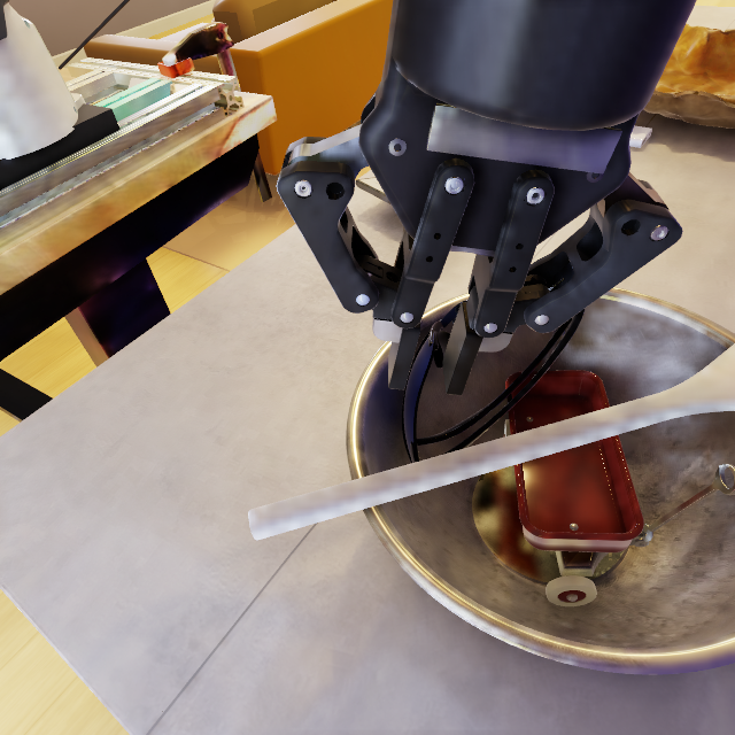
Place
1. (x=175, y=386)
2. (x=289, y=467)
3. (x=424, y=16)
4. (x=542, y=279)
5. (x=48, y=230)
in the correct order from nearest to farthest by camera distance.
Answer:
(x=424, y=16)
(x=542, y=279)
(x=289, y=467)
(x=175, y=386)
(x=48, y=230)

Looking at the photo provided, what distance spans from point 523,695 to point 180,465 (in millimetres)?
221

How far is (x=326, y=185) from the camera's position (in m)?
0.17

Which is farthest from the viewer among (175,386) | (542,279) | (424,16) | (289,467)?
(175,386)

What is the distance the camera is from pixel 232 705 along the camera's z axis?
0.24m

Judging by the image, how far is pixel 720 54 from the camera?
0.64 meters

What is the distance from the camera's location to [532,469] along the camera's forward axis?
0.27m

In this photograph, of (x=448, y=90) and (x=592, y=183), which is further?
(x=592, y=183)

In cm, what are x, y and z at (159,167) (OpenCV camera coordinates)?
(-22.9, -22.1, 59.9)

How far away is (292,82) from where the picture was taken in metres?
1.79

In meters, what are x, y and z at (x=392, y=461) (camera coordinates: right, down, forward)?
(0.013, 0.047, 0.276)

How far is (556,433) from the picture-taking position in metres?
0.22

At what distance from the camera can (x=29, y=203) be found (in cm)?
51.9

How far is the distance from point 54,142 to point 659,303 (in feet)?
1.81

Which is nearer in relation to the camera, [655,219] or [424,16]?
[424,16]

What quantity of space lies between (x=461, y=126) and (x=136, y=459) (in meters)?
0.28

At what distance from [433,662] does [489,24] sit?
0.787 feet

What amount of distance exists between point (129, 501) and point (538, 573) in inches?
9.02

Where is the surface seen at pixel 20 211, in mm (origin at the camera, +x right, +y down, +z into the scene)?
(-328, -147, 514)

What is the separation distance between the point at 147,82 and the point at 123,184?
20.0 cm

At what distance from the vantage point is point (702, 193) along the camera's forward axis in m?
0.49

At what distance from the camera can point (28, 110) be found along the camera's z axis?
497 millimetres

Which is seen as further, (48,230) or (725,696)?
(48,230)
